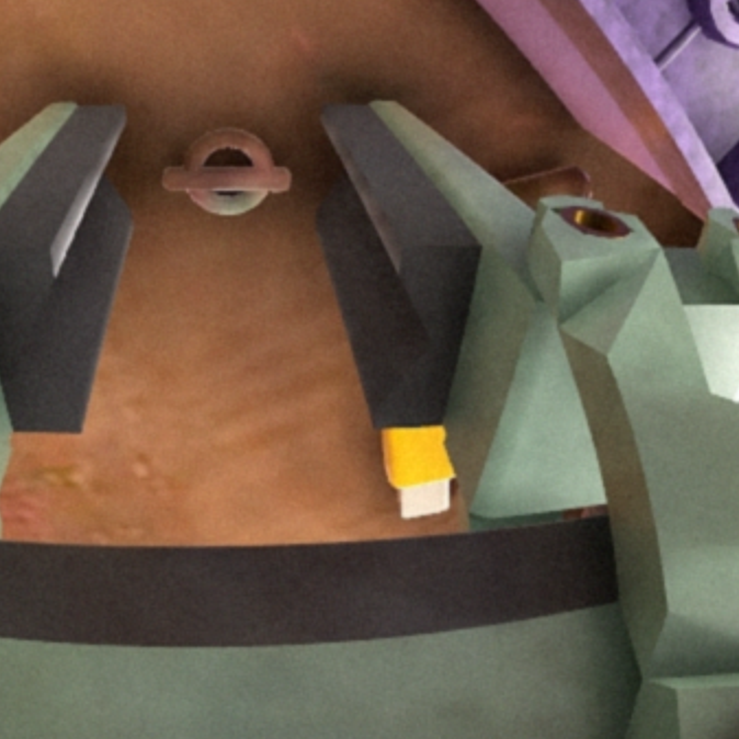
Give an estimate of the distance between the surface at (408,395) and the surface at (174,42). About 2.6 inches
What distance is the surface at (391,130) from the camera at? About 3.4 inches
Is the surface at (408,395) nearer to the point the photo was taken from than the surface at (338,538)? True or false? True
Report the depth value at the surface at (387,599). About 1.0 inches
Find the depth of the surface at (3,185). About 2.3 inches
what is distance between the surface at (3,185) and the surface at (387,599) About 2.2 inches
